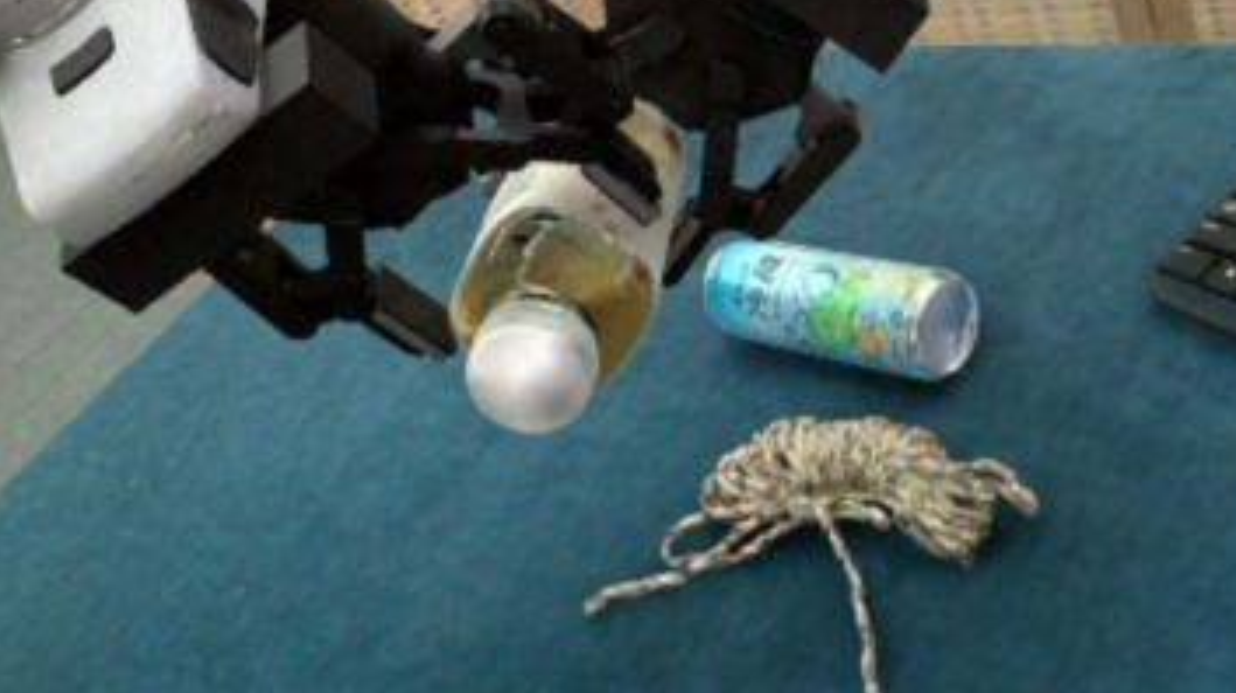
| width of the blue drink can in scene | 5.5 centimeters |
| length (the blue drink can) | 15.5 centimeters |
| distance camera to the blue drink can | 84.2 centimeters |
